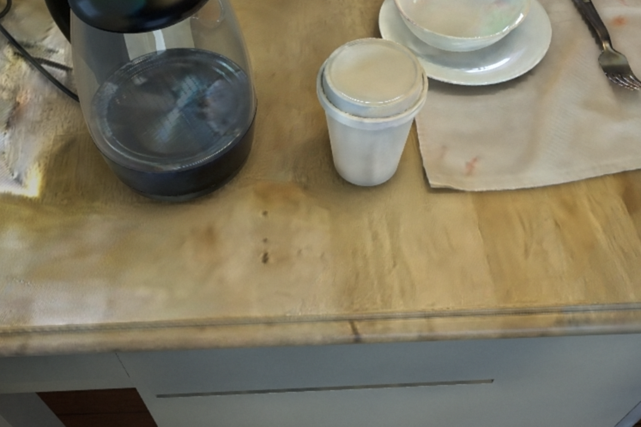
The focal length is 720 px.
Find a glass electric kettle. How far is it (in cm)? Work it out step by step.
Pixel: (190, 40)
Endpoints: (75, 82), (240, 26)
Size in pixels = √((240 − 75)² + (82 − 26)²) = 174 px
True size ≈ 14.1 cm
Depth = focal length × true size / size in pixels = 720 × 14.1 / 174 = 58.3 cm
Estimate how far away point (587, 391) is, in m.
0.726
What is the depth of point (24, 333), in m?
0.595
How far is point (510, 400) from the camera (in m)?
0.745
